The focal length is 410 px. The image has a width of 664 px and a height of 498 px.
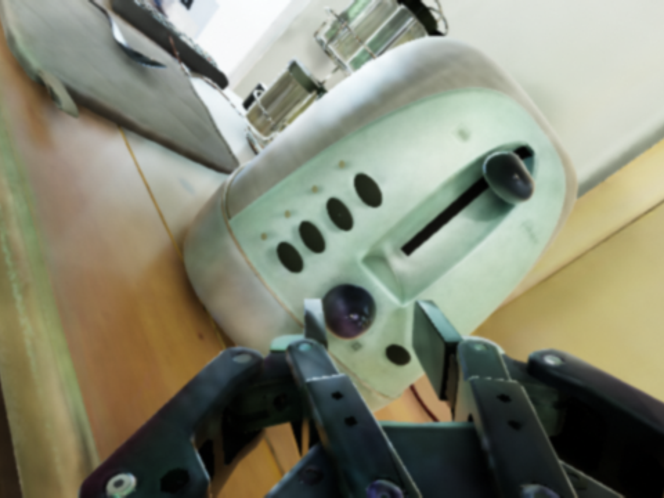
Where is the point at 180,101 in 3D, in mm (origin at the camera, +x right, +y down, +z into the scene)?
(-146, -141, 379)

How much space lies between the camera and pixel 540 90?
56.7 cm

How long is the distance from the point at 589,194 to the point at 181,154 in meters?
0.394

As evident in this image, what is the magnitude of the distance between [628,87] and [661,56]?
4.5 centimetres

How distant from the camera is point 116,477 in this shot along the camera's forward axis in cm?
7.4

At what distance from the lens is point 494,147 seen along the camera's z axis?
17.7cm

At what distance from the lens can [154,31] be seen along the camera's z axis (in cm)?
47.2

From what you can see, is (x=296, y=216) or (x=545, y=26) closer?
(x=296, y=216)

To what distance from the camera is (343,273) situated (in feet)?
0.606

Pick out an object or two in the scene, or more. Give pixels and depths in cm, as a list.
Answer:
- wire rack [334,56]: 45.3 cm
- silver spoon [136,56]: 32.9 cm

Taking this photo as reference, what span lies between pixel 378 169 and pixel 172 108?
25.0 cm

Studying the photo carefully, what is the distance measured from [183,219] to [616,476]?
0.769 ft

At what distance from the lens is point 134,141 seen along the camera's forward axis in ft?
0.897

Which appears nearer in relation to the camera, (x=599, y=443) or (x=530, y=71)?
(x=599, y=443)

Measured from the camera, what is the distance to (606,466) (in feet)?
0.357

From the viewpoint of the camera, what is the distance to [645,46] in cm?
52.5

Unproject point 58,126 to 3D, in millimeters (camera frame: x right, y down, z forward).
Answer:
(-151, -68, 213)

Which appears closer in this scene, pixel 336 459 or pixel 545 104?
pixel 336 459
